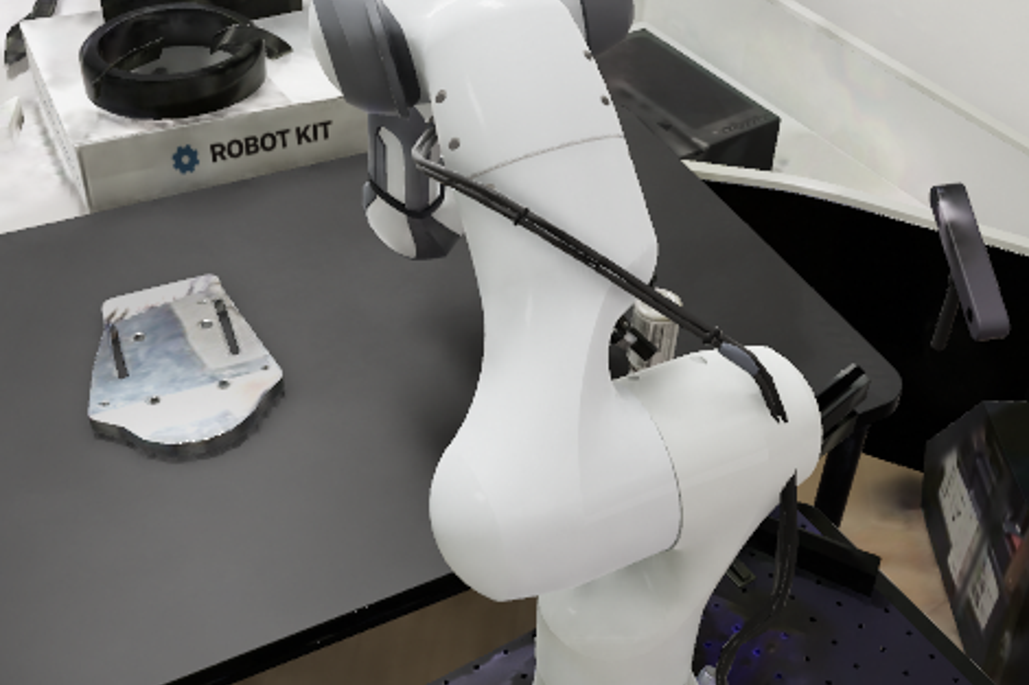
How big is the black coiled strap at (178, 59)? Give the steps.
Physical span: about 26.7 cm
Edge pixels: (81, 72), (291, 46)
Span in pixels = sqrt((291 - 81)^2 + (72 - 46)^2) = 212 px
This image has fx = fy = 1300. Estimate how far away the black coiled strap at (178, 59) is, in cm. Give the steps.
Depth = focal length * physical span / span in pixels = 1300 * 26.7 / 212 = 163.7 cm
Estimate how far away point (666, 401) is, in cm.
76.7
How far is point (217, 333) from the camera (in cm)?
139.0
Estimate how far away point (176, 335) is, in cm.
138.1
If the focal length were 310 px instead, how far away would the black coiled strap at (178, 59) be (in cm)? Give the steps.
Depth = focal length * physical span / span in pixels = 310 * 26.7 / 212 = 39.0 cm
